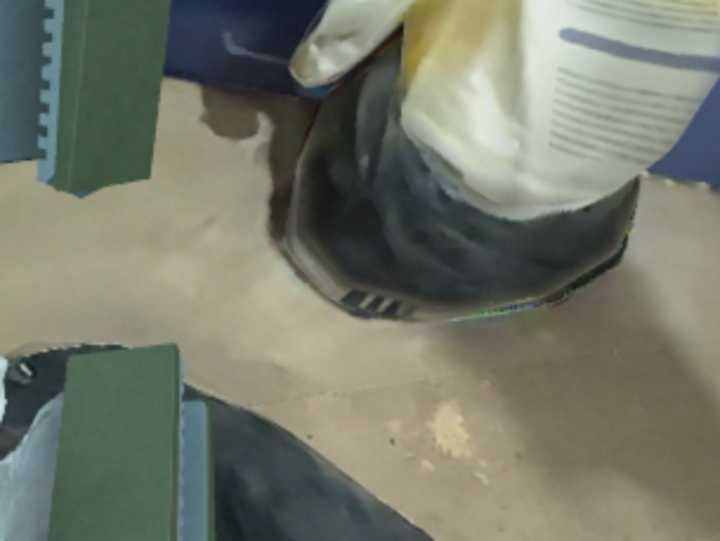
How far away from the viewer does pixel (626, 362) sit?
1.31 meters
Depth reading at pixel (362, 426)?
1.14 meters
From the camera, how far is pixel (286, 445)?
0.53 meters
Estimate how far from the lens pixel (260, 57) is.
1.34 meters
How far from the camera would you say pixel (603, 53) is?
0.94 meters
What's the camera depth reading for pixel (121, 192)?
1.22 meters
Find the depth of pixel (258, 284).
1.21 meters
